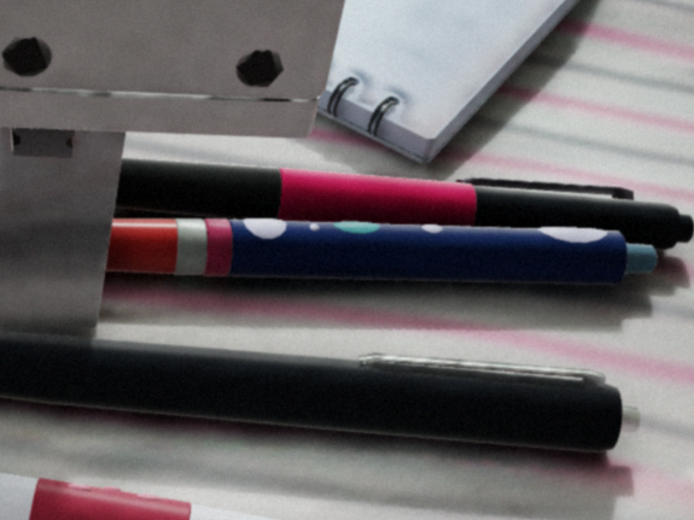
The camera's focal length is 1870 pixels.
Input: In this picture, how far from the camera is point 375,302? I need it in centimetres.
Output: about 35.1 cm
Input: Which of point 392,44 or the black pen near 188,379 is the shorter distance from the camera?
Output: the black pen near 188,379
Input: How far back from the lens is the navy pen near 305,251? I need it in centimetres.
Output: about 34.5 cm
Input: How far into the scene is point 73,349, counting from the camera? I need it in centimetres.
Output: about 31.0 cm
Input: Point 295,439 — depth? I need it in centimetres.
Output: about 32.1 cm
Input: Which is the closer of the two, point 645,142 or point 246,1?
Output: point 246,1
